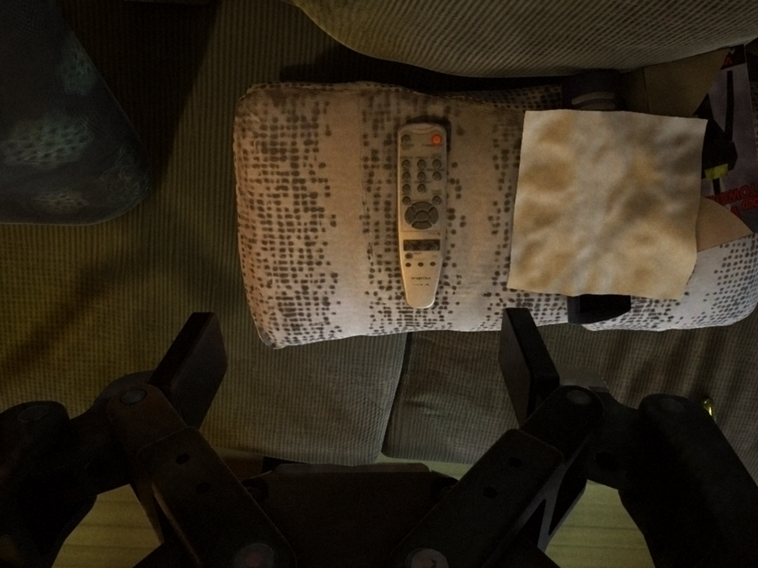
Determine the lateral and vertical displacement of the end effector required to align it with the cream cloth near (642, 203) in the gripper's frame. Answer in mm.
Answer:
241 mm right, then 58 mm down
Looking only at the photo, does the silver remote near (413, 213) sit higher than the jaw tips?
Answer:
yes
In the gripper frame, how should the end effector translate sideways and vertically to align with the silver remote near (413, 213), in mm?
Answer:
37 mm right, then 68 mm down
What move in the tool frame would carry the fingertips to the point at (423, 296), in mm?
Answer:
48 mm right, then 147 mm down, then 291 mm forward
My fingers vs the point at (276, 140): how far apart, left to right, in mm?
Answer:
86 mm left
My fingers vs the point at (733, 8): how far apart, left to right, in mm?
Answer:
238 mm right
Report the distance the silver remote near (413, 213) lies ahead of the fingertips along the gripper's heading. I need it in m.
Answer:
0.302 m
